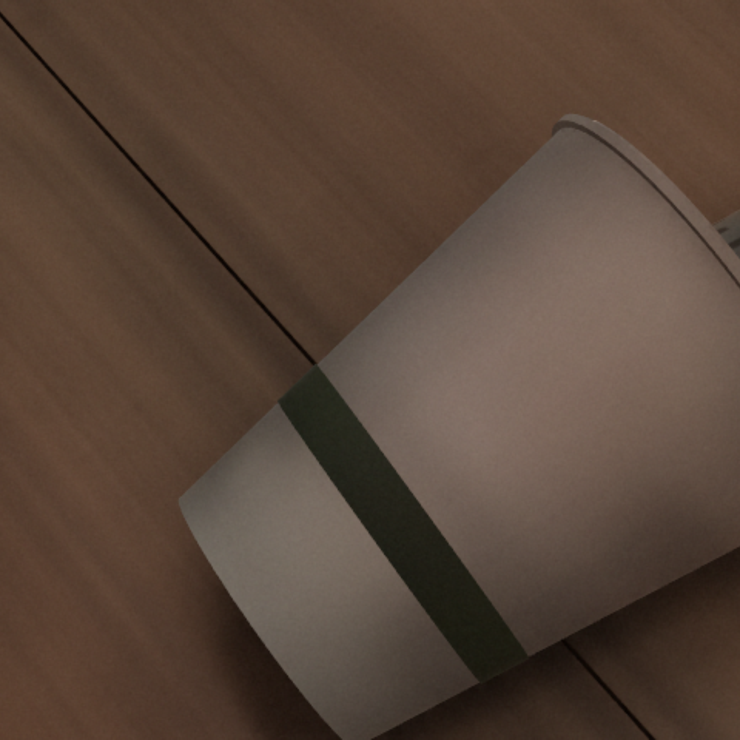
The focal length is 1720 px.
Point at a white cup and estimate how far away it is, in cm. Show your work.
Location: (423, 558)
Opposite edges: (381, 302), (624, 605)
Span in pixels = √((624 - 381)² + (605 - 302)²) = 388 px
Actual span ≈ 7.3 cm
Depth = focal length × actual span / span in pixels = 1720 × 7.3 / 388 = 32.4 cm
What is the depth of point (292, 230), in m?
0.41
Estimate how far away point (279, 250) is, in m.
0.41
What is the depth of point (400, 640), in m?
0.31
